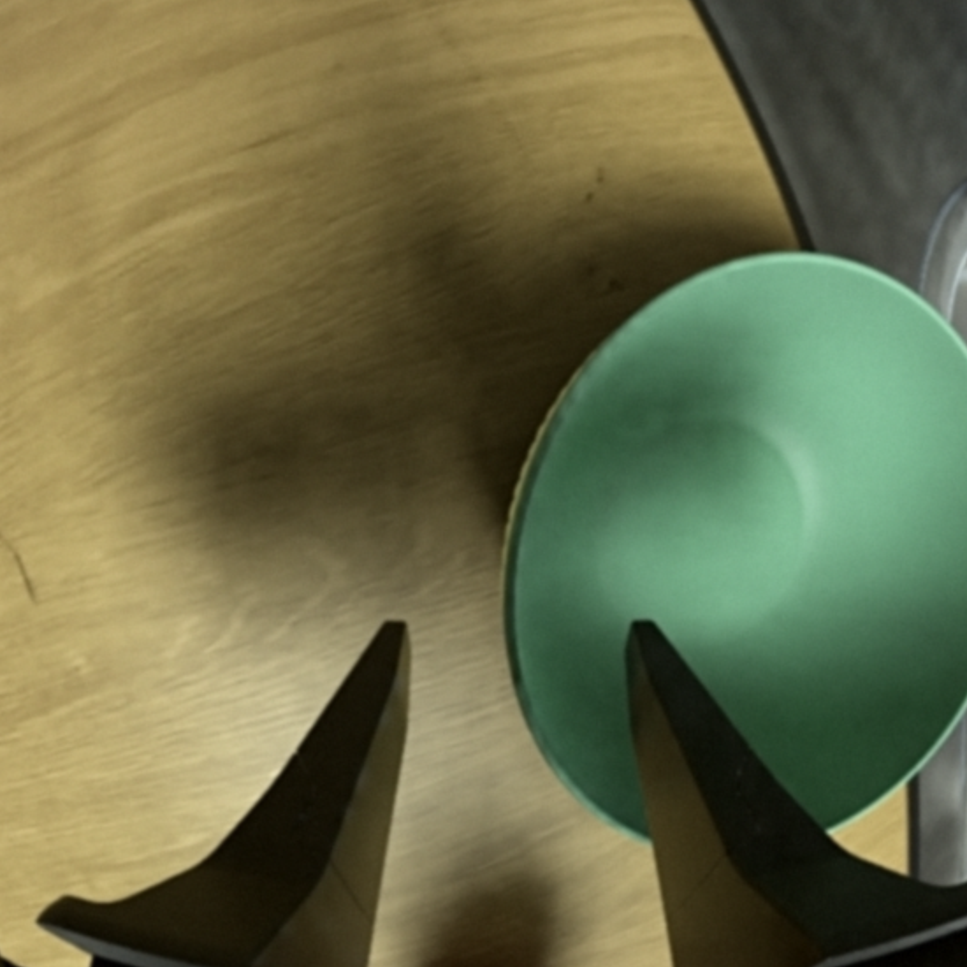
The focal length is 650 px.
Q1. Is the spot at (656, 275) left or right of the gripper, and by how much?
A) left by 0.05 meters
B) right by 0.05 meters
A1. B

Q2. What advance is still needed to bring the fingertips level with the spot at (625, 2)?
A) 0.04 meters
B) 0.06 meters
C) 0.17 meters
D) 0.10 meters
A2. C

Q3. Estimate how far from the lens the spot at (421, 806) is.
A) 0.20 meters
B) 0.04 meters
C) 0.02 meters
D) 0.09 meters
A3. A

Q4. How far to go forward till I'm level with the spot at (656, 275)?
A) 0.11 meters
B) 0.06 meters
A4. A

Q5. Is the gripper pointing at the spot at (421, 806) tightly enough, meaning within 0.047 meters?
A) No
B) Yes
A5. A

